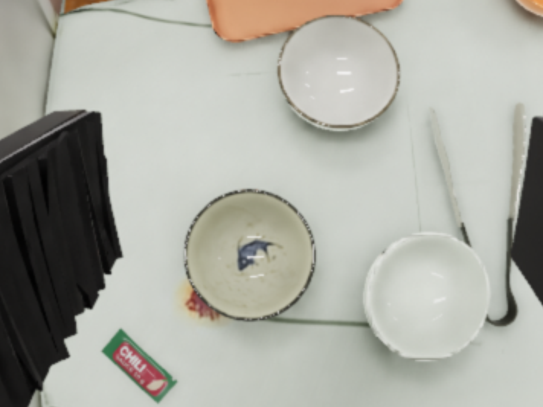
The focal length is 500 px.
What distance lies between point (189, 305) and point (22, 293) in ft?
1.426

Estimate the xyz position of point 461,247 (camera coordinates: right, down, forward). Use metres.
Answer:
(0.171, 0.041, 0.426)

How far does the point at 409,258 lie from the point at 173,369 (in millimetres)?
257

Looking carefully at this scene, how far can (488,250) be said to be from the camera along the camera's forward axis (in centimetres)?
47.6

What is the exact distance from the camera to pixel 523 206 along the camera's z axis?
7.8 centimetres

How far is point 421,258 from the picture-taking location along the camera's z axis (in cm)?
46.3

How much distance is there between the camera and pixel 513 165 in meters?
0.484

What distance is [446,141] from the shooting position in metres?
0.492

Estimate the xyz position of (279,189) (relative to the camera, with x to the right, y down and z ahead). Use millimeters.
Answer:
(8, -14, 491)

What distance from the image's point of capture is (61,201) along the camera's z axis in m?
0.068

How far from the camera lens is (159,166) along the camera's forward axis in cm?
49.7

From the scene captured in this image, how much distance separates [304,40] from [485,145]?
220mm

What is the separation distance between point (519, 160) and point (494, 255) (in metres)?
0.103

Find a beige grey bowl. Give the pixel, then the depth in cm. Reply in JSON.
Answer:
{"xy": [223, 256], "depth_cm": 47.3}

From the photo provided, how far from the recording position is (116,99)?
1.667 feet

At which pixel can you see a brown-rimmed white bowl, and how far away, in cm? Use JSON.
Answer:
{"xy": [351, 70], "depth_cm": 49.4}
